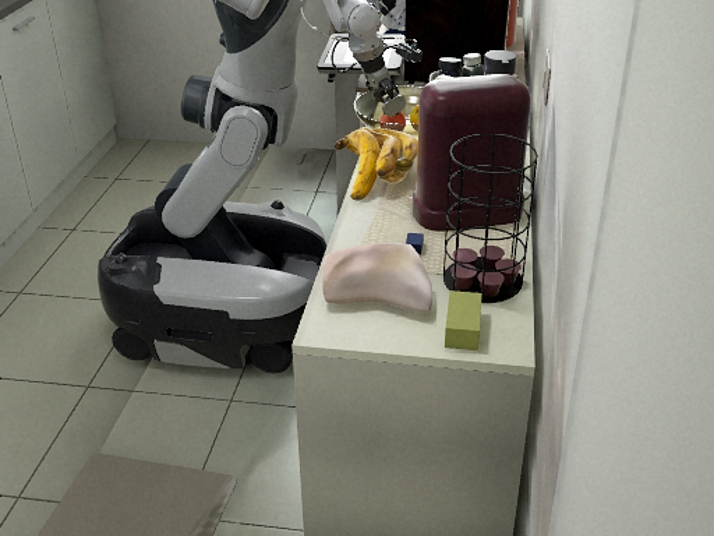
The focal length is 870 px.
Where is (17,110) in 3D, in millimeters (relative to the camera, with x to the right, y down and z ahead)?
(-1322, -611, 3374)

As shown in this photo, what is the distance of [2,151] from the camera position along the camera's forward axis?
3.287 metres

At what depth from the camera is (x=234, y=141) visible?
251.9 cm

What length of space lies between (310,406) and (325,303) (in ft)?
0.606

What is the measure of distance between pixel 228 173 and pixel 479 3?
87.0cm

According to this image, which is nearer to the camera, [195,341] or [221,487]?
[221,487]

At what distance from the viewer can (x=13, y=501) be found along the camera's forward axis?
2374 mm

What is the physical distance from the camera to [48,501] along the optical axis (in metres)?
2.372

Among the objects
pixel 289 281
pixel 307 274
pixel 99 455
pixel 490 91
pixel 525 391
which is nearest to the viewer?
pixel 525 391

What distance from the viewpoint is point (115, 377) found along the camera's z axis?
110.74 inches

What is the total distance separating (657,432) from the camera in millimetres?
580

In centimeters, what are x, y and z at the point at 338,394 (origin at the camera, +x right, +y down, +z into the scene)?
(-3.3, 21.8, 149.8)

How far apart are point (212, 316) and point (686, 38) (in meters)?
2.177

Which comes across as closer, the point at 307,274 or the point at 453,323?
the point at 453,323

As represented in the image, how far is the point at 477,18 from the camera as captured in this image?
2.361m

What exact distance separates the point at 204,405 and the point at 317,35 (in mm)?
1969

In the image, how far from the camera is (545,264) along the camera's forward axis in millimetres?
1536
